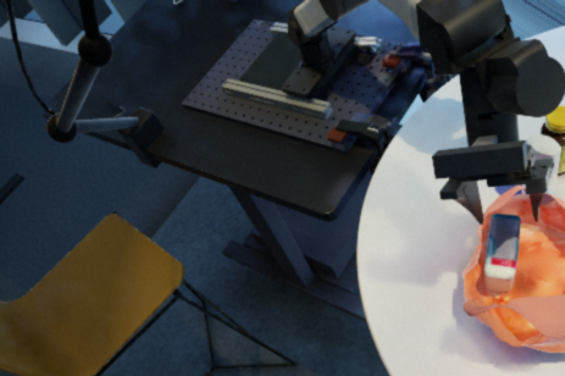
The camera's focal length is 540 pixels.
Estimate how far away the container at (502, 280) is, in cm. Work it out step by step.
True size ≈ 10.4 cm
Edges: (497, 290), (506, 214)
Size in the image = √((506 − 497)² + (290 − 214)²) = 77 px
Distance from the camera = focal length × true size ÷ size in the image = 540 × 10.4 ÷ 77 = 72.9 cm
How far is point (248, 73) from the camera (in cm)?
119.7
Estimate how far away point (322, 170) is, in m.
1.030
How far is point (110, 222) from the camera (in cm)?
159.7
